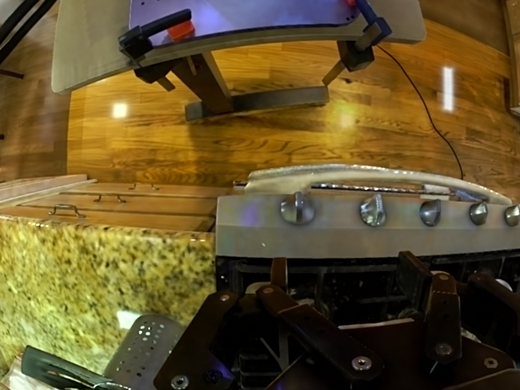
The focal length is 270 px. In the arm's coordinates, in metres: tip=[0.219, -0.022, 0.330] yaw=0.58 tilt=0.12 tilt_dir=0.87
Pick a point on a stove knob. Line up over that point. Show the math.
Stove knob: pixel (293, 212)
Spot straight below the gripper: (294, 202)
Gap right in the picture ≈ -0.001 m
Gap up in the picture ≈ -0.015 m
Picture right, in the arm's axes = (cos(yaw), sin(yaw)) = (cos(0.58), sin(0.58)) = (0.836, 0.548)
Picture up, in the arm's axes = (-sin(yaw), cos(yaw)) = (-0.548, 0.836)
Move = gap right × picture right + gap up × picture up = -0.001 × (0.836, 0.548) + (-0.015) × (-0.548, 0.836) = (0.007, -0.013) m
Target = tip + move = (0.219, -0.022) + (0.007, -0.013) = (0.226, -0.035) m
Distance to move = √(0.007² + (-0.013)²) = 0.015 m
Lined up before moving (within 0.02 m)? 0.015 < 0.02, so yes
